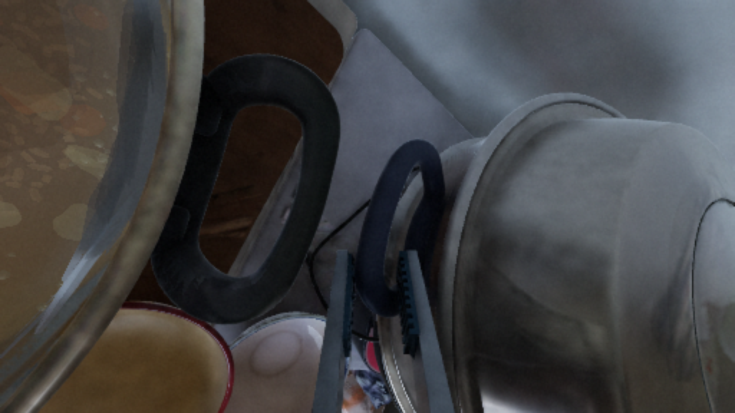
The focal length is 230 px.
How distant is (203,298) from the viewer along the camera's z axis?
81 millimetres

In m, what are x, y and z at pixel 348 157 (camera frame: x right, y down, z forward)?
(-0.031, -0.079, 0.368)

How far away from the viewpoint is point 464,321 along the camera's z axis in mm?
124

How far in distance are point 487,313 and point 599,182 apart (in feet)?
0.288

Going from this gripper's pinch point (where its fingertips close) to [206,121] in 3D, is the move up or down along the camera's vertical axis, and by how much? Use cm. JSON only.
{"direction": "up", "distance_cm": 6.5}

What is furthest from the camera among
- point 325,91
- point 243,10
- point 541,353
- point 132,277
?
point 243,10

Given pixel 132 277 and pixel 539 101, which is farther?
pixel 539 101

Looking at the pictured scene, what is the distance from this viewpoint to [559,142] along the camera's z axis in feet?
0.482

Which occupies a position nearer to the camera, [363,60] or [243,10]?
[243,10]

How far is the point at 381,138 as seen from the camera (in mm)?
391

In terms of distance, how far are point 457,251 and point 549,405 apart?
75 mm

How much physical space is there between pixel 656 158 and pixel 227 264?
1.211 feet

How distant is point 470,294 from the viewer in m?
0.128

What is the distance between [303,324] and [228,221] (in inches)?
8.25

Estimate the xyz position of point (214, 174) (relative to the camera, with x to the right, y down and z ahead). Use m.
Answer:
(-0.064, -0.014, 0.097)

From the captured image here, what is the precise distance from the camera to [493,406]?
0.384 feet

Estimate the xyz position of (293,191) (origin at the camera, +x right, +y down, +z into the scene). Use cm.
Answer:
(-10.8, -2.2, 33.6)

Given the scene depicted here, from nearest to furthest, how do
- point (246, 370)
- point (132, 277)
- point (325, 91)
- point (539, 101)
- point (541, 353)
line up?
point (132, 277)
point (325, 91)
point (541, 353)
point (539, 101)
point (246, 370)

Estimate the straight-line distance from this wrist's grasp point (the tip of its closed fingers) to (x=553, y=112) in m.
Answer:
0.183

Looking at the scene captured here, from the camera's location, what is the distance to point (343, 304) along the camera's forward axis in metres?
0.098

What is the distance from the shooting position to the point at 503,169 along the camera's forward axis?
0.494 feet

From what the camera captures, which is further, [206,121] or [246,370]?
[246,370]

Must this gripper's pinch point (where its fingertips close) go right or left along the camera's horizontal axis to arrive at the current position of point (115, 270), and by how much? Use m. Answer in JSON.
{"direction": "left", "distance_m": 0.072}

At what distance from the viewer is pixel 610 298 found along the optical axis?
96mm

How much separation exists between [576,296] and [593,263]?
17 millimetres

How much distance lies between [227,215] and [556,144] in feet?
1.014

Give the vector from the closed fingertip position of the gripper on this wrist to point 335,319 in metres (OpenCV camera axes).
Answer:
(-0.018, 0.014, -0.033)
